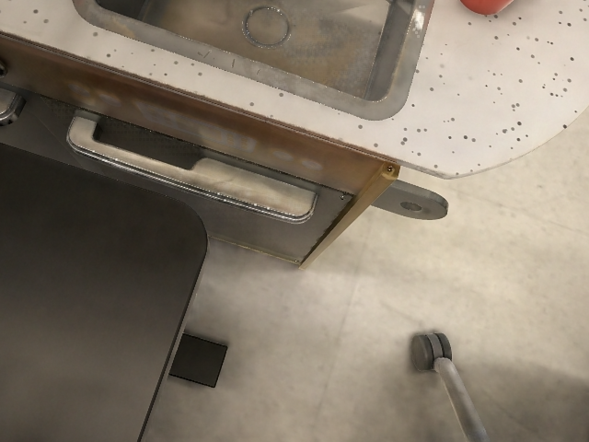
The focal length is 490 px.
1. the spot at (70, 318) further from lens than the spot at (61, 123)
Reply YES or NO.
NO.
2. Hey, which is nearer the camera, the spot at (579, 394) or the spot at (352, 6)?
The spot at (352, 6).
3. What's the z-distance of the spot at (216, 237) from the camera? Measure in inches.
33.6 in.
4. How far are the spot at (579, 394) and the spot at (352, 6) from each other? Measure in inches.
32.5 in.
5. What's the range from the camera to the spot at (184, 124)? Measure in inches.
16.0 in.
